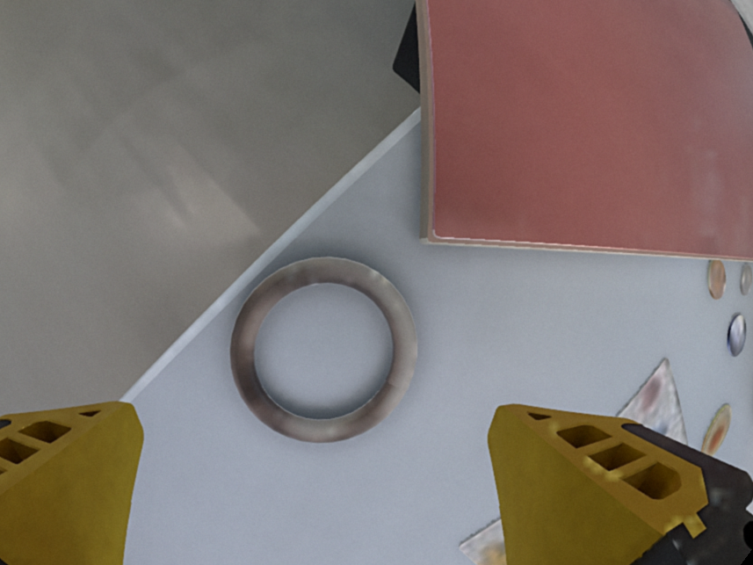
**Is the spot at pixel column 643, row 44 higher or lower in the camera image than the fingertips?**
higher

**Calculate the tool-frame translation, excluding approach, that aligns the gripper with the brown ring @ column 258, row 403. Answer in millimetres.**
left by 22 mm and down by 27 mm

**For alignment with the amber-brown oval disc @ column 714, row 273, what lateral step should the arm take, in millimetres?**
right by 250 mm

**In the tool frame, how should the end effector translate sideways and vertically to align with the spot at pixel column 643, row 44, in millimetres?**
right by 185 mm and up by 138 mm

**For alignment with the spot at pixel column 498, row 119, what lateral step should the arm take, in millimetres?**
right by 71 mm

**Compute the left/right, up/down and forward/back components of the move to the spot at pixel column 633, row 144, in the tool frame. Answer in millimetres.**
right by 151 mm, up by 76 mm and forward by 70 mm

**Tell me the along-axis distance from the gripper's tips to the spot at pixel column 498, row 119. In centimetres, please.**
7.1 cm

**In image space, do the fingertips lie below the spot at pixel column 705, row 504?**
no

